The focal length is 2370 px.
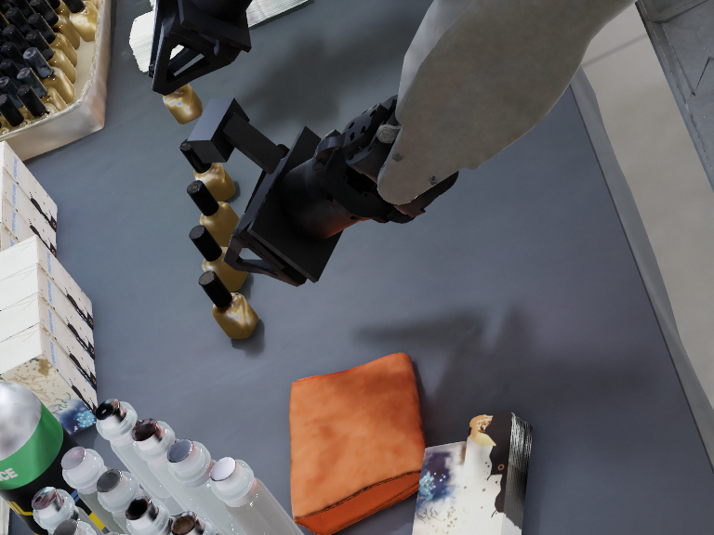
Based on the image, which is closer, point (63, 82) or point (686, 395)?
point (686, 395)

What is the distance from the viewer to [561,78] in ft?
5.126

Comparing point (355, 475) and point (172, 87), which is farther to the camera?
point (172, 87)

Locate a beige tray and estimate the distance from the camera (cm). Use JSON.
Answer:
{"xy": [61, 132], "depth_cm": 220.4}

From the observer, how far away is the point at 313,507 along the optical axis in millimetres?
1707

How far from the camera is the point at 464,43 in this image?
155.2 cm

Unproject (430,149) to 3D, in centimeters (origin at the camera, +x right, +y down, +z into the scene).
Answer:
(5.0, -8.0, 160.0)

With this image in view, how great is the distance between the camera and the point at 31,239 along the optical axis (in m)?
1.983

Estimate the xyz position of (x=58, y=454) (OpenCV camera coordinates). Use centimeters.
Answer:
(-22.5, 14.1, 178.1)

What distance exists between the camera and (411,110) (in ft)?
5.198

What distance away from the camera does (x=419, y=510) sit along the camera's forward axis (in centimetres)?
166.7

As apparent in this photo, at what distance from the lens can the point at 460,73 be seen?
1564 mm

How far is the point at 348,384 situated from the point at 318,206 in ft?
0.538

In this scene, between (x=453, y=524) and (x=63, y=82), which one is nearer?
(x=453, y=524)

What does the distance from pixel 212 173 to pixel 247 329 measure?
0.181 metres

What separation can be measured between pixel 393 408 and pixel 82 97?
58.3cm

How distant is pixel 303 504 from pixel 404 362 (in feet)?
0.488

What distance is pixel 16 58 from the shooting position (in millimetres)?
2257

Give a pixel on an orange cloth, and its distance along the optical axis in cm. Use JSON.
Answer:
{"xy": [377, 453], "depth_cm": 172.3}
